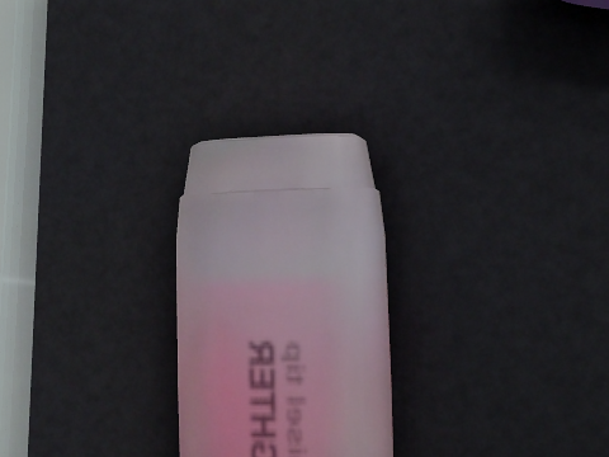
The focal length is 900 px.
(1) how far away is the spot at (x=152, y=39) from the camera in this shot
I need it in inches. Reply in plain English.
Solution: Somewhere near 4.6 inches.
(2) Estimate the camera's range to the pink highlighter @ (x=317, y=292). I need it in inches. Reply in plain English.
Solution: Close to 3.9 inches.
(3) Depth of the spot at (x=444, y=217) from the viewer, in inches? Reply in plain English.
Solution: The camera is 4.3 inches from the spot at (x=444, y=217).
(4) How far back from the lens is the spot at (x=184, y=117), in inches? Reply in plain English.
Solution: About 4.5 inches from the camera.
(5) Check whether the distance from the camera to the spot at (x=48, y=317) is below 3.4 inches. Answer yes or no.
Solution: no
